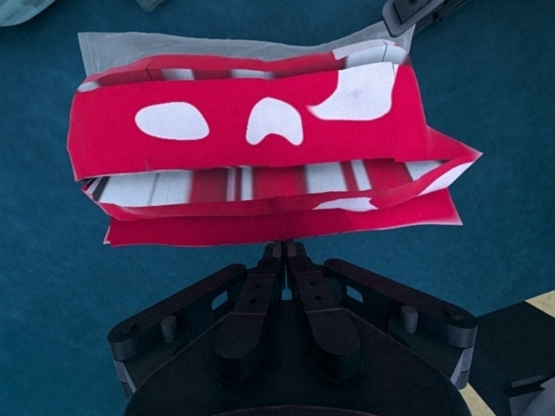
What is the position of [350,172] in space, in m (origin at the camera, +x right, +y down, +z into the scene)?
(0.044, -0.021, 0.121)

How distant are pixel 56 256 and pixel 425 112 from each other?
46.2 cm

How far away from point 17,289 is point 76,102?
0.323 meters

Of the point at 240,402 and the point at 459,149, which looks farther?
the point at 459,149

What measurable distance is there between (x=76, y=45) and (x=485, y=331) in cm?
70.2

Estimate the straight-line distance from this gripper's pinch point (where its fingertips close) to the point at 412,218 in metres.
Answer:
0.092

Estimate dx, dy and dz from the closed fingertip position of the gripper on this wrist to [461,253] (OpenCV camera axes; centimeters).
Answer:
(21.5, 2.1, 9.1)

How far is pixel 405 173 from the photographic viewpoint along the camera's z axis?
0.389 feet

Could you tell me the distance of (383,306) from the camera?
0.264ft

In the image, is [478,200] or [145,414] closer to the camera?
[145,414]

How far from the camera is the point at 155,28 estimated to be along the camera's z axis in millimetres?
195

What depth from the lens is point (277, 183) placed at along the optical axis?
12.1cm

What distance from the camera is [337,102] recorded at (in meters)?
0.101

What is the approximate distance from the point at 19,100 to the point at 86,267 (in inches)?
7.76

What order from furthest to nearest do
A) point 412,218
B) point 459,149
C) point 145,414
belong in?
point 412,218
point 459,149
point 145,414

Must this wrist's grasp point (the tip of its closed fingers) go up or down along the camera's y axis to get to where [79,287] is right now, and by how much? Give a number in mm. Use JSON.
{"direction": "down", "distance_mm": 70}

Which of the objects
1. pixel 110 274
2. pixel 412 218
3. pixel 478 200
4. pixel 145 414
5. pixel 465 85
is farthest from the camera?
pixel 110 274

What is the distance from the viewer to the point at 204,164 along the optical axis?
105mm

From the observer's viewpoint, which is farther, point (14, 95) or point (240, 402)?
point (14, 95)

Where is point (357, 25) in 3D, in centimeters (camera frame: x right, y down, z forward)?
(7.6, -17.4, 19.2)

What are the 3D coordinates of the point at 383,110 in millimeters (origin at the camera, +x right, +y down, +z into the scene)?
(52, -48, 98)

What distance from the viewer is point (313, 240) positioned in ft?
0.792

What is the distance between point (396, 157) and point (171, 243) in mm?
144

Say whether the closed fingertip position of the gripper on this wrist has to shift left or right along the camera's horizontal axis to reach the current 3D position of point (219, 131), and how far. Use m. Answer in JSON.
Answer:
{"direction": "left", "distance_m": 0.035}

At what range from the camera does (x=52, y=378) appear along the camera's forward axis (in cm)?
29.8

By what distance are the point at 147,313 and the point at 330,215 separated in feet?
0.367

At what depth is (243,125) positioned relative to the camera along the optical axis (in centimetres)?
10.4
